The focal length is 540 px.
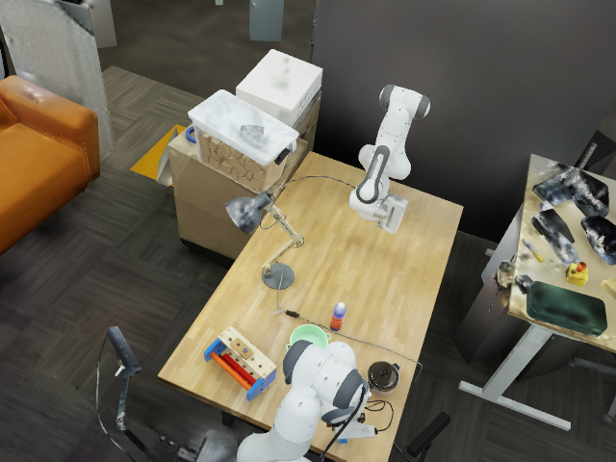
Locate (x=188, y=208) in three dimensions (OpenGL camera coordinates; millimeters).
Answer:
(-688, 130, -3135)

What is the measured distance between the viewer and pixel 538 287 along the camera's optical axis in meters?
2.378

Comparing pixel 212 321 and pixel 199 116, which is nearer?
pixel 212 321

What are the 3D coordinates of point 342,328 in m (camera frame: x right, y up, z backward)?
(0.146, -0.416, -2.299)

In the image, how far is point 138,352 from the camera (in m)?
2.951

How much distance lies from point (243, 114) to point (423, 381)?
5.747 ft

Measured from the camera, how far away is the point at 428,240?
270.5cm

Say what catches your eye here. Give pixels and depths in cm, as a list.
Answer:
- black pot lid [385,371]: 208.0 cm
- wooden toy [256,361]: 202.1 cm
- desk lamp [242,209]: 205.9 cm

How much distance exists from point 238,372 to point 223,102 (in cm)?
131.3

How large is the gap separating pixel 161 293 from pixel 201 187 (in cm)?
72.9

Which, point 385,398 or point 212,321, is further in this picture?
point 212,321

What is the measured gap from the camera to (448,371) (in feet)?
10.106

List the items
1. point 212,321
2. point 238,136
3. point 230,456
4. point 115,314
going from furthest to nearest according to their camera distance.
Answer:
1. point 115,314
2. point 238,136
3. point 212,321
4. point 230,456

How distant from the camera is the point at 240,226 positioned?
2.064 metres

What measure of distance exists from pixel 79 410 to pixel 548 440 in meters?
2.435

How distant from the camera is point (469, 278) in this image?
3.563 m

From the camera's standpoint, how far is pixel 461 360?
3.137m

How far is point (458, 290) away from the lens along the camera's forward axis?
11.440 feet
